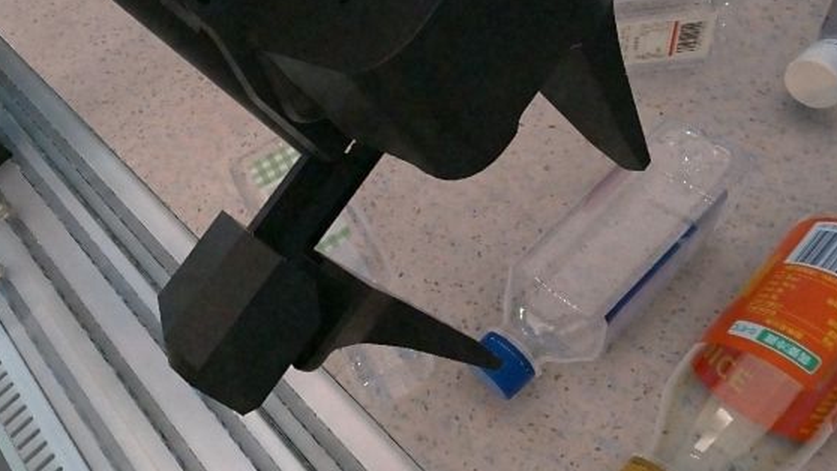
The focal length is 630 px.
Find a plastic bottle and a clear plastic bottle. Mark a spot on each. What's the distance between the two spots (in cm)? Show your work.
Plastic bottle: at (752, 380), depth ≈ 24.0 cm
Clear plastic bottle: at (599, 266), depth ≈ 28.3 cm
Difference across the image ≈ 6.1 cm
Depth difference = 28.3 - 24.0 = 4.3 cm
Distance = √(difference across the image² + depth difference²) = √(6.1² + 4.3²) = 7.5 cm
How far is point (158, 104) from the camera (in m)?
0.490
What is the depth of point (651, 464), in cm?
24.7
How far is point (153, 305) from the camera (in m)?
0.399
